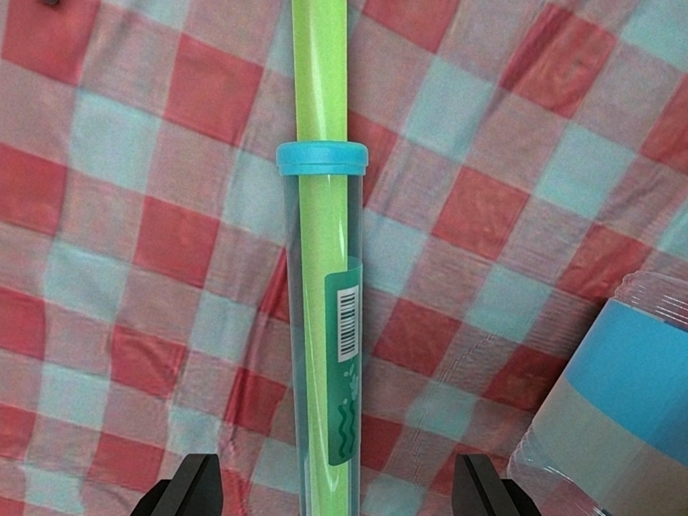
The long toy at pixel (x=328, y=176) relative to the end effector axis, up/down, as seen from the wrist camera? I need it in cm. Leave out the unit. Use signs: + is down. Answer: -8.0
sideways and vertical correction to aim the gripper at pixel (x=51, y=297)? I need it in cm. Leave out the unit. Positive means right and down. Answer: [-12.9, -2.7]
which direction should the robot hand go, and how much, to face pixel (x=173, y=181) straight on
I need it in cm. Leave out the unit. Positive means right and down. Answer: [-6.8, -7.8]
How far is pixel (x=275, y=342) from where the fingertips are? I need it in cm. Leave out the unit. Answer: 7.2
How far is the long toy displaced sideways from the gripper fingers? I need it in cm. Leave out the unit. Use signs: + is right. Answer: -0.3
